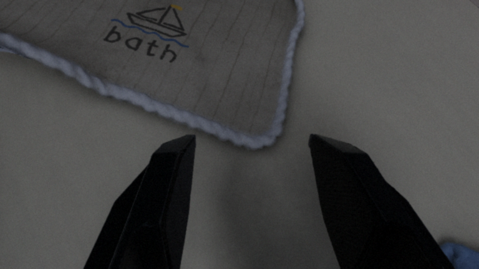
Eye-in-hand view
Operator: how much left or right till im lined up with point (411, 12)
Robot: Right by 182 mm.
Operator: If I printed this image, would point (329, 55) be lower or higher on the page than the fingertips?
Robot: Higher.
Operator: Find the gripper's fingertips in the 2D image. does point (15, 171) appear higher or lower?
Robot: Lower.
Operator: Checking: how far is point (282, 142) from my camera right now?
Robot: 175 mm.
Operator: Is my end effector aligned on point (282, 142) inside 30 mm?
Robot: No.
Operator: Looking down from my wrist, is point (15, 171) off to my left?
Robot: Yes.
